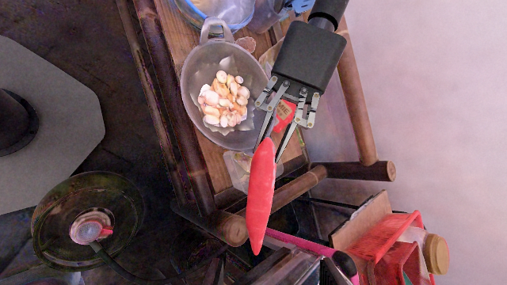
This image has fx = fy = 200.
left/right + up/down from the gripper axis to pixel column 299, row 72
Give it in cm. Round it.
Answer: right 5 and up 19
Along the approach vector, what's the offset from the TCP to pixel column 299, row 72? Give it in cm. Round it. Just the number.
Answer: 15
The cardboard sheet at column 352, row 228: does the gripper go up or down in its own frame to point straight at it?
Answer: down
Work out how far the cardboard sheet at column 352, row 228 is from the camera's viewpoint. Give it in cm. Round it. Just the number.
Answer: 49
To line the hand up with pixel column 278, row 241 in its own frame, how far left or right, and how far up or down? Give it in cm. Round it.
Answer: right 5 and down 16
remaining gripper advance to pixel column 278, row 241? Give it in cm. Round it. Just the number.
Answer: 30
